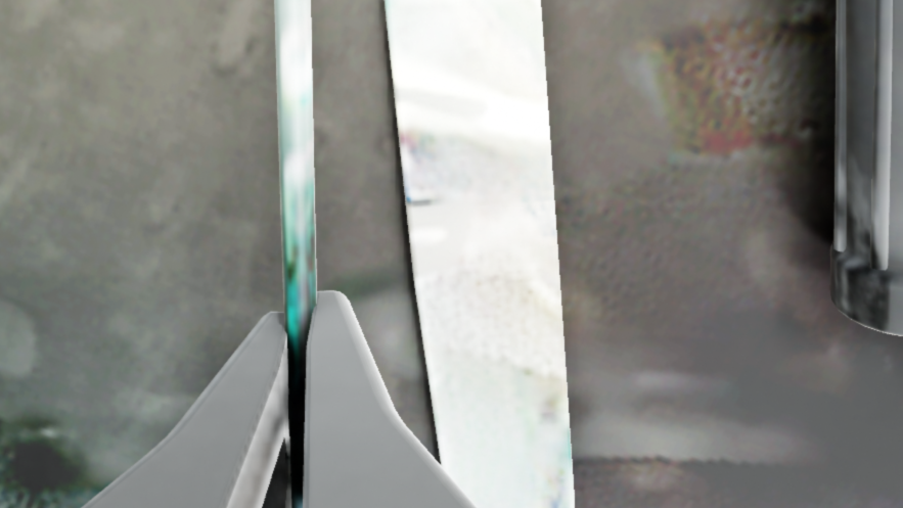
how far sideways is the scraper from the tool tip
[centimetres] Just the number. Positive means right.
2.8
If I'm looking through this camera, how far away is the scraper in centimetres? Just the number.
16.3
